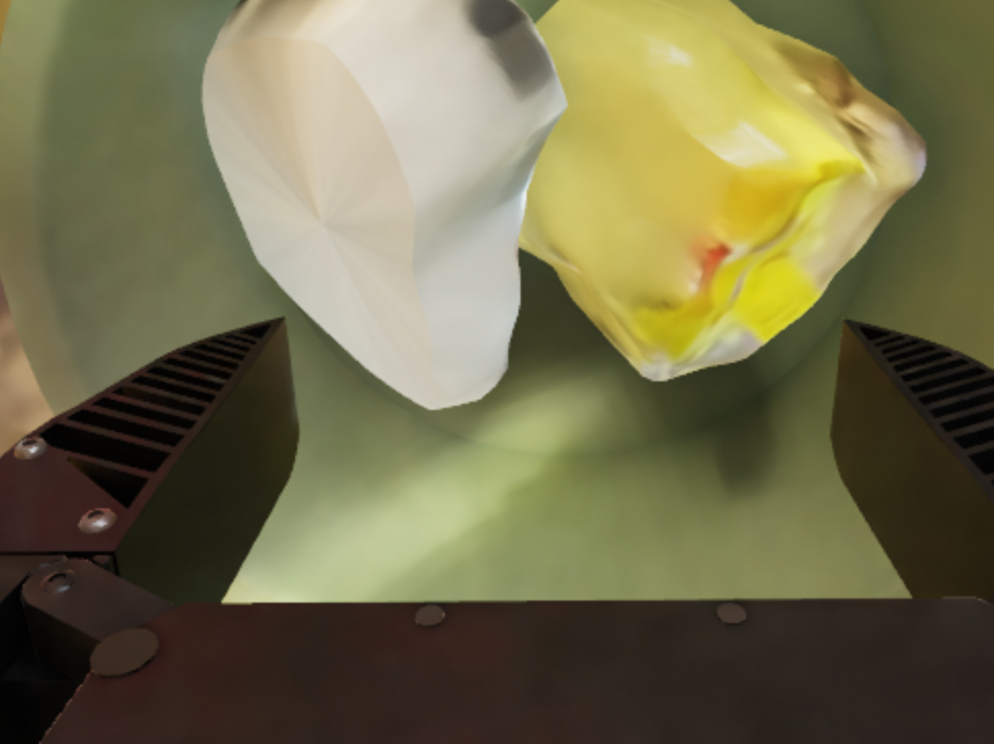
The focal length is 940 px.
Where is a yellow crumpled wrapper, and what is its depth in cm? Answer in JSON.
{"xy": [775, 142], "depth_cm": 24.3}
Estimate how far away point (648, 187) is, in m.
0.25
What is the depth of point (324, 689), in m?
0.07
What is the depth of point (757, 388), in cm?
34.3
